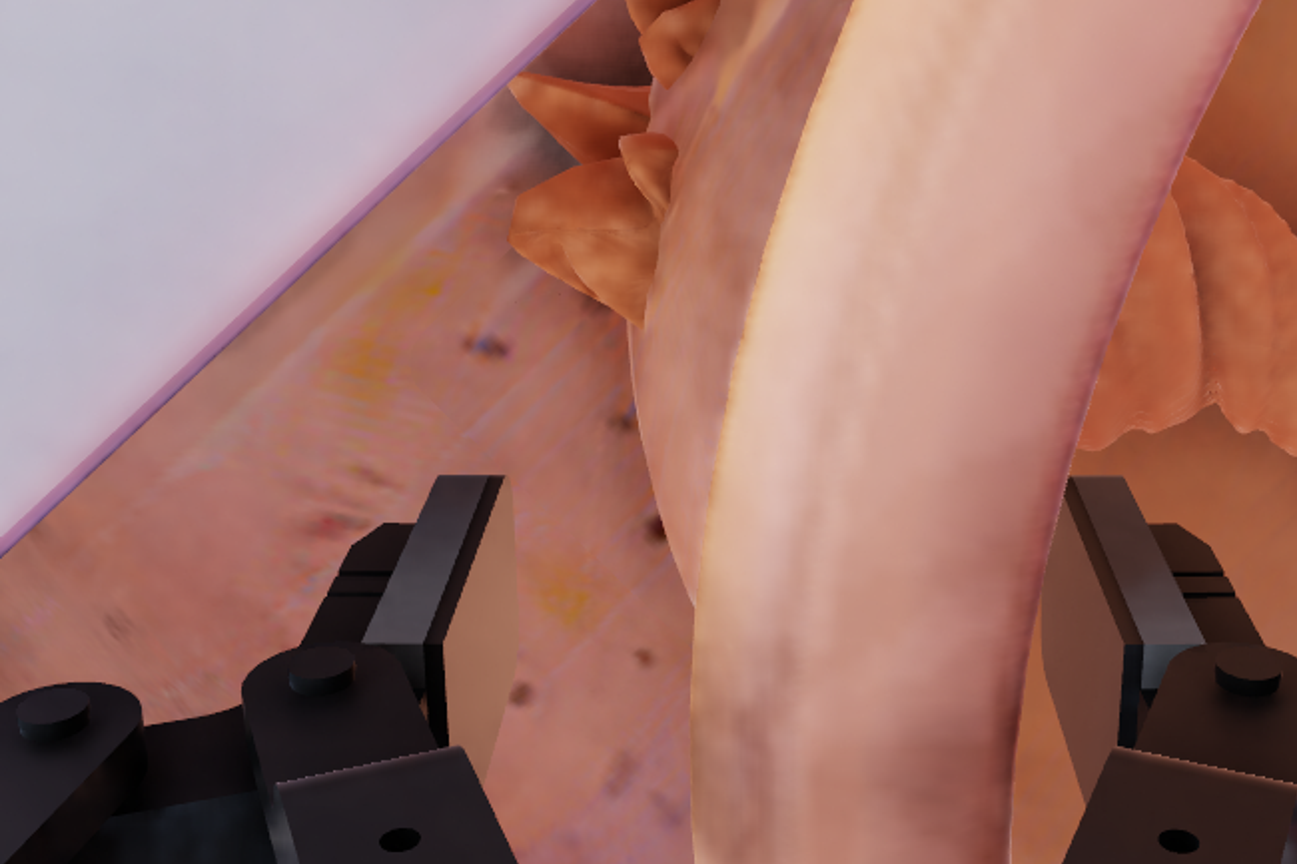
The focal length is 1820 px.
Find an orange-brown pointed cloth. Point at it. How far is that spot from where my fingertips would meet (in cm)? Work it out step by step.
Where the fingertips would meet: pixel (780, 574), depth ≈ 18.1 cm
Orange-brown pointed cloth: pixel (613, 232), depth ≈ 24.9 cm
Forward = object depth - fingertip depth = 24.9 - 18.1 = 6.8 cm
Right of the fingertips ≈ -2.2 cm
Down from the fingertips ≈ -3.7 cm
Total distance = √(forward² + right² + down²) = √(6.8² + (-2.2)² + (-3.7)²) = 8.0 cm
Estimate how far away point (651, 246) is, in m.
0.250
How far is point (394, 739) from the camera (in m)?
0.130
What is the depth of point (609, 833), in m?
0.319
